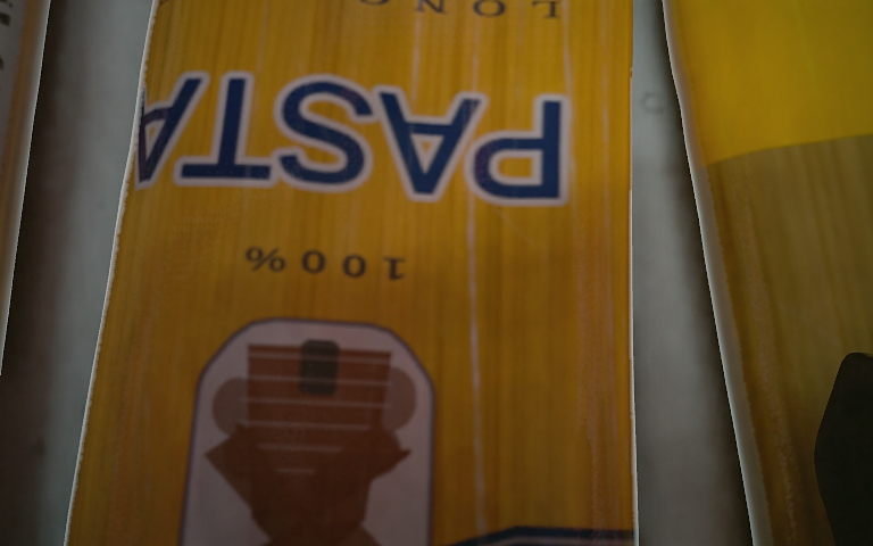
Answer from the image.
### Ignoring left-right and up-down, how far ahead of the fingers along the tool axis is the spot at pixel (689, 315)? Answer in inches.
The fingertips would draw level with the spot at pixel (689, 315) after a forward move of 2.1 in.

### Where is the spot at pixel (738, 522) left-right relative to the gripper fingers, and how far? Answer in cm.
The side-to-side move that centers the gripper on the spot at pixel (738, 522) is 5.9 cm to the right.

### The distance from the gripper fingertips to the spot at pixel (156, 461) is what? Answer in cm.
The distance from the fingertips to the spot at pixel (156, 461) is 3.7 cm.

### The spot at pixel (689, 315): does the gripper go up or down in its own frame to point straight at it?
In the gripper frame, pointing straight at the spot at pixel (689, 315) requires the gripper to move down.

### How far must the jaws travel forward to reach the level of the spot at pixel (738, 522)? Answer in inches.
The forward offset of the spot at pixel (738, 522) from the gripper's fingertips along the gripper's pointing direction is 1.2 in.

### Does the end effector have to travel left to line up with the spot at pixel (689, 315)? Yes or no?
No

